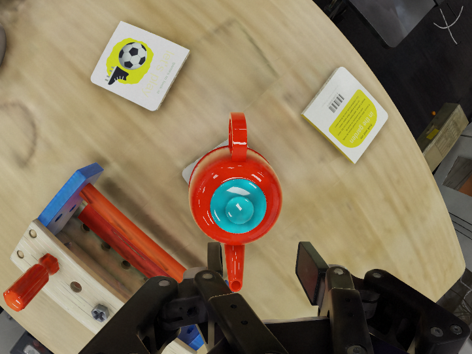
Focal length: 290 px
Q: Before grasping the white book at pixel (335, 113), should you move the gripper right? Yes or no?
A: yes
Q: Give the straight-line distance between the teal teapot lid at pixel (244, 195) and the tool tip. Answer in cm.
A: 11.5 centimeters
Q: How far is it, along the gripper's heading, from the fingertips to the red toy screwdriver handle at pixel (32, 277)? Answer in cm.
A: 5.1 centimeters
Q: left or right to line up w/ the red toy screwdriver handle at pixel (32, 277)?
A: left
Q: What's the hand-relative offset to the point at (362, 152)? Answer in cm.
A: right 17.8 centimeters / up 4.8 centimeters / forward 20.2 centimeters
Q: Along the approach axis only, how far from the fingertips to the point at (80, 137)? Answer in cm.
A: 21.7 centimeters
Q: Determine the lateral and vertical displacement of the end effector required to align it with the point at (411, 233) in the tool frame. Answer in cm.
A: right 30.9 centimeters / down 7.6 centimeters
